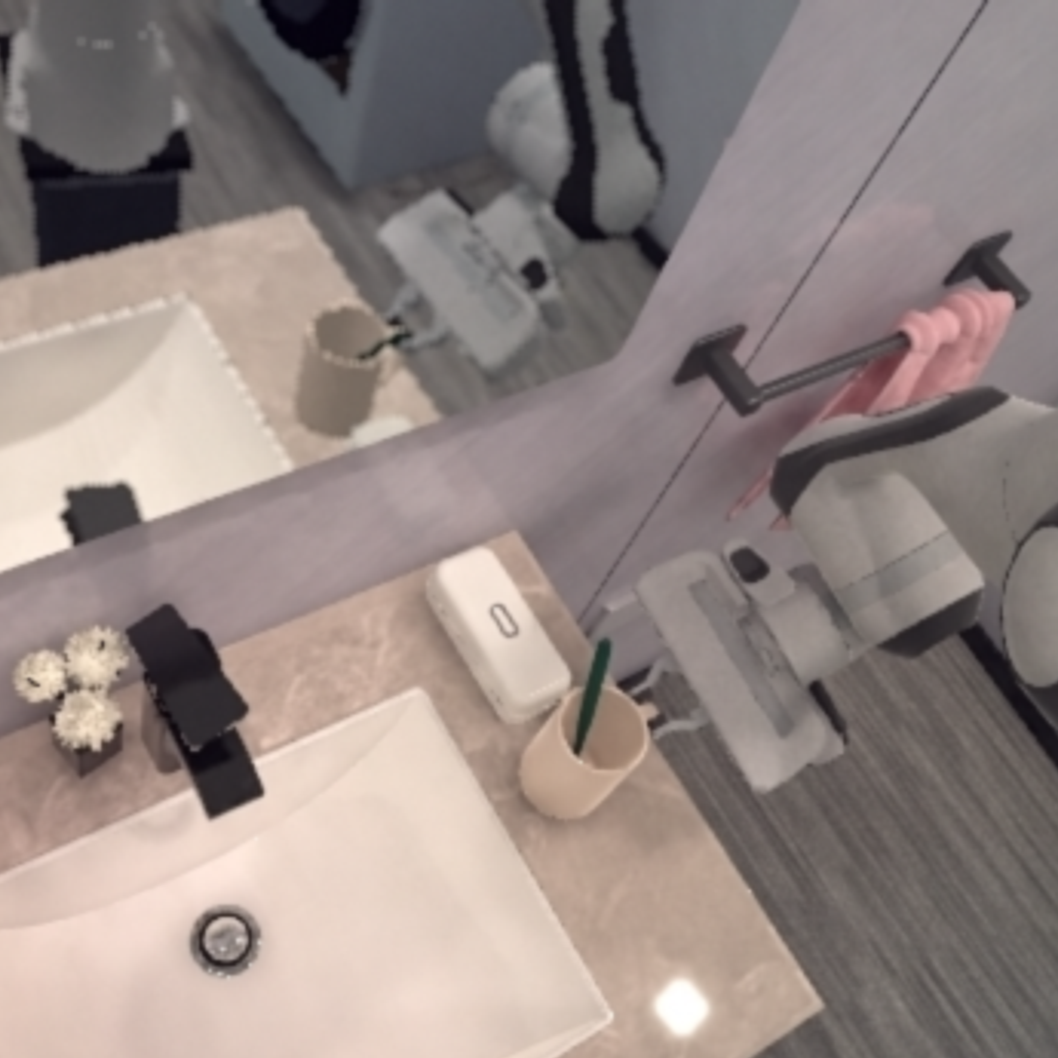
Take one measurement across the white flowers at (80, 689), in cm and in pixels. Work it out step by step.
Physical size ≈ 7.2 cm
Edge pixels: (64, 652), (104, 741)
Size in the image = √((104 − 64)² + (741 − 652)²) = 98 px
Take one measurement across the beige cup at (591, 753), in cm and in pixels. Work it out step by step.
Physical size ≈ 7.6 cm
Edge pixels: (545, 720), (625, 778)
Size in the image = √((625 − 545)² + (778 − 720)²) = 99 px
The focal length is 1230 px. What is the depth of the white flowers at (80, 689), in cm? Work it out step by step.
Depth = focal length × physical size ÷ size in the image = 1230 × 7.2 ÷ 98 = 90.4 cm
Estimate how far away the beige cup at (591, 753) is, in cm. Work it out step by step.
Depth = focal length × physical size ÷ size in the image = 1230 × 7.6 ÷ 99 = 94.4 cm
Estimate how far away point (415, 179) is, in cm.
63.6
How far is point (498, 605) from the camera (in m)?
1.072
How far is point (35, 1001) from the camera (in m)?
0.964
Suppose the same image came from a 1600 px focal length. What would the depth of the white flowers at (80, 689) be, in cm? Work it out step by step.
Depth = focal length × physical size ÷ size in the image = 1600 × 7.2 ÷ 98 = 117.6 cm
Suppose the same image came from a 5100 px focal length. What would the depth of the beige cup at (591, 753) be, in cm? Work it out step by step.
Depth = focal length × physical size ÷ size in the image = 5100 × 7.6 ÷ 99 = 391.5 cm
